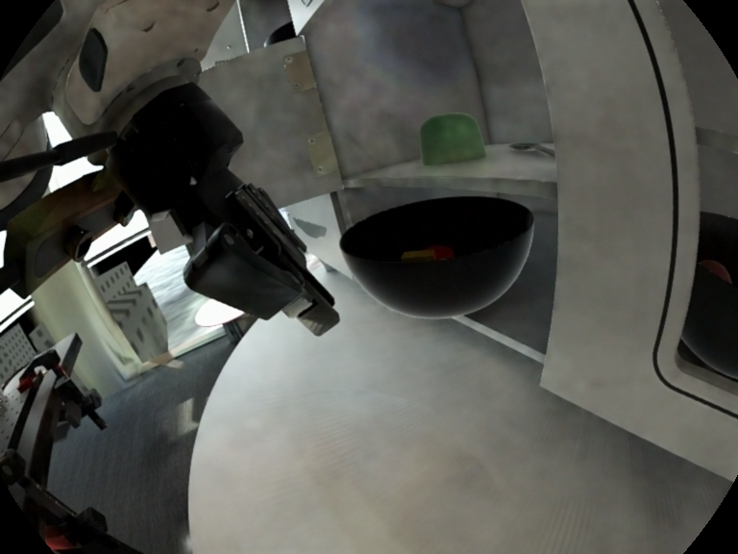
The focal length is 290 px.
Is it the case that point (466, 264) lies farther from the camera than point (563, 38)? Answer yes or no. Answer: Yes.
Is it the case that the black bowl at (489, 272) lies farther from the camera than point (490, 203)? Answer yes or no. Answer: No.
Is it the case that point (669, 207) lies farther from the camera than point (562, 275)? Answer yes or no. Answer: No.
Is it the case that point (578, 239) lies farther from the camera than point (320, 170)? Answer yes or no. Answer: No.
